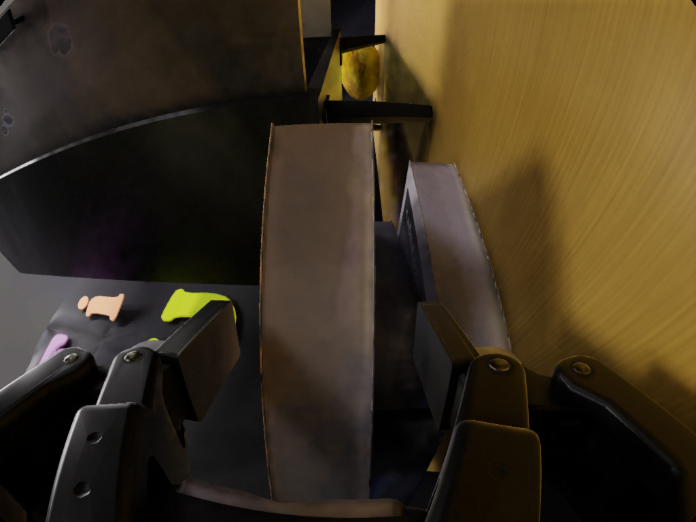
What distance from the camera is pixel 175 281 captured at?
494mm

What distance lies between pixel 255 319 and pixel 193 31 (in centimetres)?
72.6

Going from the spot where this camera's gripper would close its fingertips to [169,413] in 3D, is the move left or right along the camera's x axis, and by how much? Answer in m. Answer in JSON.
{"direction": "left", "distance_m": 0.033}

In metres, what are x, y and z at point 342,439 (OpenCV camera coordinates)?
(-0.002, 0.067, 0.097)

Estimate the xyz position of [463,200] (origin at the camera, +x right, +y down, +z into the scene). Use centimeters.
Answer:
(7.9, -4.2, 19.1)

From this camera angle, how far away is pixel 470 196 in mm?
189

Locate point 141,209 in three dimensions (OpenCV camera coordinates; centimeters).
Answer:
(-29.5, -7.4, 34.9)

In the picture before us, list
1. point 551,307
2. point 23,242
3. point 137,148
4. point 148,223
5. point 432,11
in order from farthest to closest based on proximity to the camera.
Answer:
1. point 23,242
2. point 148,223
3. point 137,148
4. point 432,11
5. point 551,307

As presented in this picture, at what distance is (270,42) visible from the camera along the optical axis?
0.218 metres

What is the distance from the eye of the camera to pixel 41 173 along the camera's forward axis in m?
0.274

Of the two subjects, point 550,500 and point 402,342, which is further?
point 550,500

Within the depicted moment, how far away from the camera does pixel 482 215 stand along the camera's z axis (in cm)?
16.9

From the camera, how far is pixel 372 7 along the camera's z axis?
0.995m

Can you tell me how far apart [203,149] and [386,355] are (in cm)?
28.5

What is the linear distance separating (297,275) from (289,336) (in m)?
0.022

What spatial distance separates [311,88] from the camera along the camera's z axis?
27.0 centimetres

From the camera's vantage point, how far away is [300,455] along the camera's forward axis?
97 mm

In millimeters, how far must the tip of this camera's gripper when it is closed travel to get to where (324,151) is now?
63

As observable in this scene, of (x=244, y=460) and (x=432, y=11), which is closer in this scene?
(x=432, y=11)

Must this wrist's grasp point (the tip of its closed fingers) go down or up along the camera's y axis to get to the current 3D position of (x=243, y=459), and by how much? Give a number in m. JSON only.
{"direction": "down", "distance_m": 0.376}

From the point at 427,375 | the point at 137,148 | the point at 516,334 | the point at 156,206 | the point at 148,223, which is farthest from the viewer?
the point at 148,223

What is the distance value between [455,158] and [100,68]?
1.281ft

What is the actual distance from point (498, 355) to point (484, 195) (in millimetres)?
136

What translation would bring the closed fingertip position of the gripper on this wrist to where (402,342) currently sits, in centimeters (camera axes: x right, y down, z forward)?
(3.6, 2.0, 4.3)

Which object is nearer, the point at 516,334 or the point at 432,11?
the point at 516,334

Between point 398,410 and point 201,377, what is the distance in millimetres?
77

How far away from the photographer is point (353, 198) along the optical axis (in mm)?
106
